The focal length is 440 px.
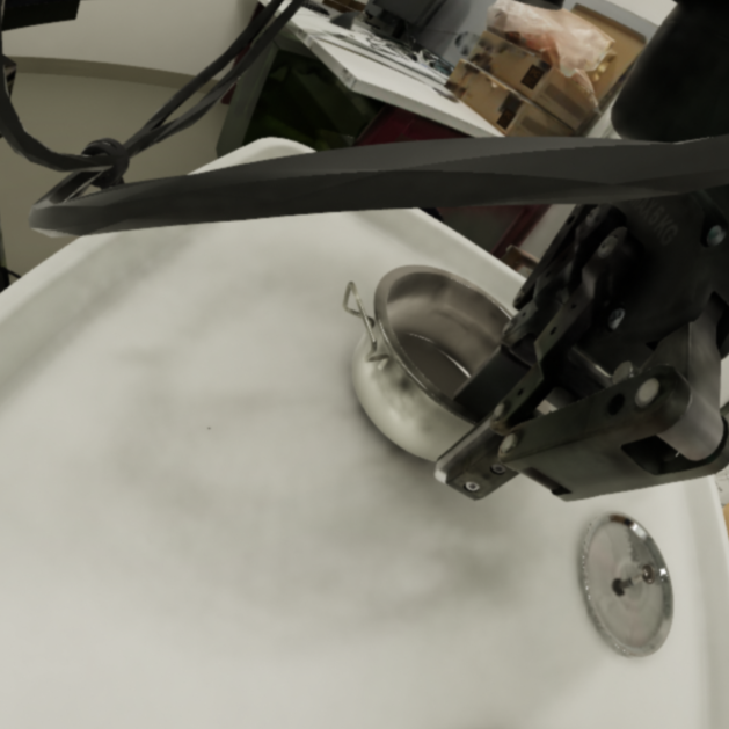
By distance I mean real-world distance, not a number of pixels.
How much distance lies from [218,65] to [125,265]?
10.0cm

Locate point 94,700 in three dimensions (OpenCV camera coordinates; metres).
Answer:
(-0.079, 0.099, 0.086)

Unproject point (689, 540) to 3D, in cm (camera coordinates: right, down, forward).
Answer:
(24.7, 13.9, 25.7)

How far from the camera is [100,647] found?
9.8 cm

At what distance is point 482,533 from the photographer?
189 mm

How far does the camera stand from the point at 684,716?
0.152 m

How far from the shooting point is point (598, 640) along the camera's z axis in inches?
6.78

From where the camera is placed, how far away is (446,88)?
113.7 cm

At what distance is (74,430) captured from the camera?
0.446ft

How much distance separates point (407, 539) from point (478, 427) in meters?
0.061

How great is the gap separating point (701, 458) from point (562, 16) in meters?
1.233

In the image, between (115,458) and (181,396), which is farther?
(181,396)

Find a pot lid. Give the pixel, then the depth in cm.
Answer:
(640, 604), 19.5 cm

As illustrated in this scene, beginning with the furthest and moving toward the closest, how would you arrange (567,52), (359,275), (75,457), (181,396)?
1. (567,52)
2. (359,275)
3. (181,396)
4. (75,457)

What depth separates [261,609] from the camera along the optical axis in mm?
130

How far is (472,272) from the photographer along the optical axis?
32.4cm

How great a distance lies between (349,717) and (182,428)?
12.2 centimetres

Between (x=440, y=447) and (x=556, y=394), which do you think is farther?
(x=440, y=447)
